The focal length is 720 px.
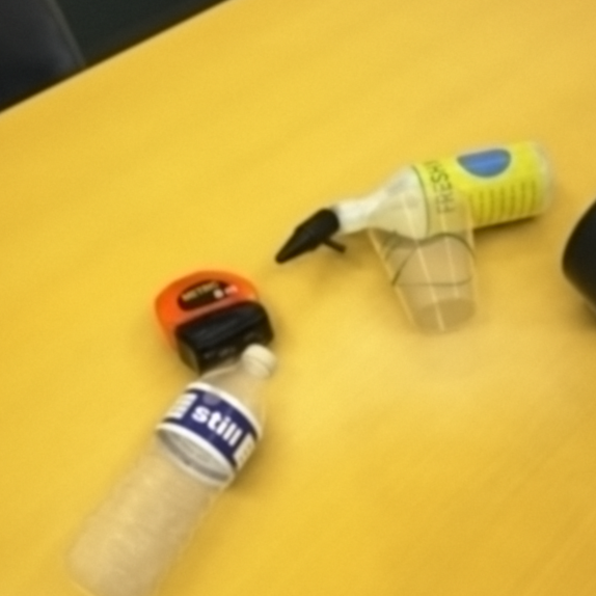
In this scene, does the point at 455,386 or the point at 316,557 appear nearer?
the point at 316,557

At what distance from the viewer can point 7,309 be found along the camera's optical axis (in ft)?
2.11

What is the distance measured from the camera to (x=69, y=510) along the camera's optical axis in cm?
50.5

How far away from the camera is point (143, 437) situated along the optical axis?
21.24 inches

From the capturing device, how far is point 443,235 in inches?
21.76

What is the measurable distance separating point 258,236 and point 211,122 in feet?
0.67

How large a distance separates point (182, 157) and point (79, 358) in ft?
0.89

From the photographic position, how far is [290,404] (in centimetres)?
54.6

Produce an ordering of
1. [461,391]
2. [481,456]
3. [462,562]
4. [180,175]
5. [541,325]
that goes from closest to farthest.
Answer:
1. [462,562]
2. [481,456]
3. [461,391]
4. [541,325]
5. [180,175]

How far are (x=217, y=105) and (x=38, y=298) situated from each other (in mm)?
320

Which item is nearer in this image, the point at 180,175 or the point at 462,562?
the point at 462,562

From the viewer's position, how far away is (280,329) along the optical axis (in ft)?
1.96

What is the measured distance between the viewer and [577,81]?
2.621 feet

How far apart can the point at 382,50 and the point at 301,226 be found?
387 millimetres

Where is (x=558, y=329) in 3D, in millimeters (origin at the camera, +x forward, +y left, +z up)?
(568, -207, -25)

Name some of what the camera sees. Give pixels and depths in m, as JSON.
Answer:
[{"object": "orange tape measure", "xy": [219, 327], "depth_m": 0.544}, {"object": "clear plastic water bottle", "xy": [143, 553], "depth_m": 0.423}, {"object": "clear plastic cup", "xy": [408, 227], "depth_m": 0.561}]

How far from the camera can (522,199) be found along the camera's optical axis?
2.025 ft

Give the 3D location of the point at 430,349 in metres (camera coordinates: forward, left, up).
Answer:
(0.568, -0.105, -0.041)
